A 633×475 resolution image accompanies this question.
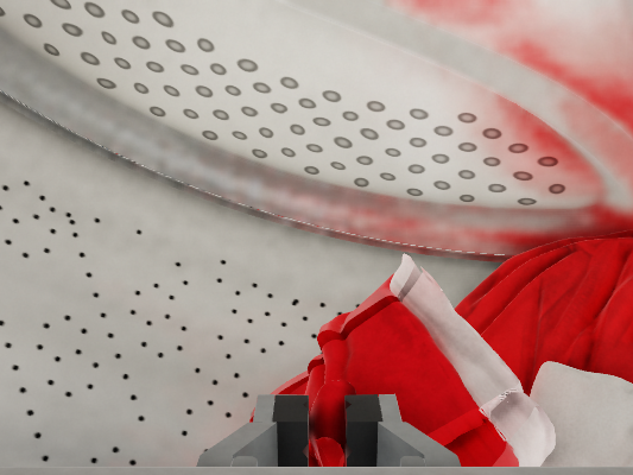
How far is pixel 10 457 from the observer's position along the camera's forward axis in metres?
0.281

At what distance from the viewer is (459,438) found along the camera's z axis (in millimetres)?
212

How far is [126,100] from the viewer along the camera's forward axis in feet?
1.043

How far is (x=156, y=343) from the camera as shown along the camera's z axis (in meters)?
0.321

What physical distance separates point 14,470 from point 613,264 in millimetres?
246

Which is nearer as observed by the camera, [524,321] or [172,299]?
[524,321]

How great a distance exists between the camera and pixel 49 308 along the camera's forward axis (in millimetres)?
305

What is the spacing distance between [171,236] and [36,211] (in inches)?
2.59

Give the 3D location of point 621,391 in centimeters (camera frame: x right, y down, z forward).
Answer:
(10.6, 5.4, 22.9)

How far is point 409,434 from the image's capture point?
165mm

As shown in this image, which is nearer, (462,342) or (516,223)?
(462,342)

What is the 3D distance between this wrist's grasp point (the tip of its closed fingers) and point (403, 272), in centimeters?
7.6

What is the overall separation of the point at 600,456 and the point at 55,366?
22.9 cm

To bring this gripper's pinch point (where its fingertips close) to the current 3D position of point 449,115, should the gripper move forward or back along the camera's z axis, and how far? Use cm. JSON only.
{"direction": "forward", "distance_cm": 7.6}

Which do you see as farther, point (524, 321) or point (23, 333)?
point (23, 333)

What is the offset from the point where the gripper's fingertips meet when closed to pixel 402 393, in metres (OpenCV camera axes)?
(0.024, -0.003, 0.011)

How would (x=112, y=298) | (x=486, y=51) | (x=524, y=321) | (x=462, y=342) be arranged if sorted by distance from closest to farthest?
1. (x=486, y=51)
2. (x=462, y=342)
3. (x=524, y=321)
4. (x=112, y=298)

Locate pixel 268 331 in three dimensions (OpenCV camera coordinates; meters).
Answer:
(-0.024, 0.048, 0.336)

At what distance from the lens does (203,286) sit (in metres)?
0.338

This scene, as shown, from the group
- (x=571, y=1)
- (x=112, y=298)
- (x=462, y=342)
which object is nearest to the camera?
(x=571, y=1)

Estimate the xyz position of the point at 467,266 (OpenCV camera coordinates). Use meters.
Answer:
(0.080, 0.015, 0.348)

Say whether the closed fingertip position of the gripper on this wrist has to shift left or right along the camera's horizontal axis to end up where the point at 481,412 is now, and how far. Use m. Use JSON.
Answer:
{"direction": "right", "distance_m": 0.049}

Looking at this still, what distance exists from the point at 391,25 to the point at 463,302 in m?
0.165

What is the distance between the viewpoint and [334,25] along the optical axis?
9.14 inches

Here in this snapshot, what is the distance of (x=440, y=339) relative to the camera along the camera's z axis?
0.730ft

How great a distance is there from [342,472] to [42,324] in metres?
0.211

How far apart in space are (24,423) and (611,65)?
266mm
